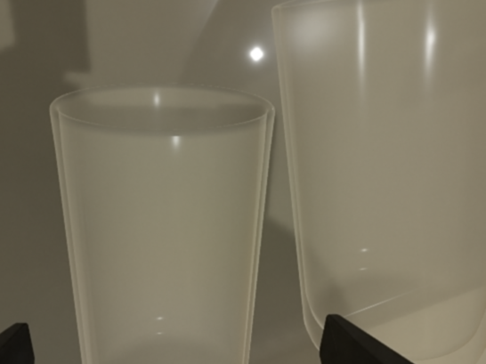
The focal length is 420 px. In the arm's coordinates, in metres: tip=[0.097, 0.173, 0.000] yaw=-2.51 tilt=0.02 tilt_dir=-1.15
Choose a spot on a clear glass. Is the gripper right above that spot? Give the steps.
Clear glass: at (184, 303)
Where the gripper would land: (178, 321)
Offset right in the picture ≈ 0.001 m
Offset up in the picture ≈ 0.005 m
Picture right, in the arm's axes = (cos(yaw), sin(yaw)) = (cos(-2.51), sin(-2.51)) = (-0.807, -0.590)
Picture up, in the arm's axes = (-sin(yaw), cos(yaw)) = (0.590, -0.807)
Move = offset right × picture right + offset up × picture up = 0.001 × (-0.807, -0.590) + 0.005 × (0.590, -0.807) = (0.002, -0.005) m
Target = tip + move = (0.097, 0.173) + (0.002, -0.005) = (0.099, 0.168) m
Length of the move = √(0.002² + (-0.005)²) = 0.005 m
Lined up (within 0.02 m)? 0.005 < 0.02, so yes
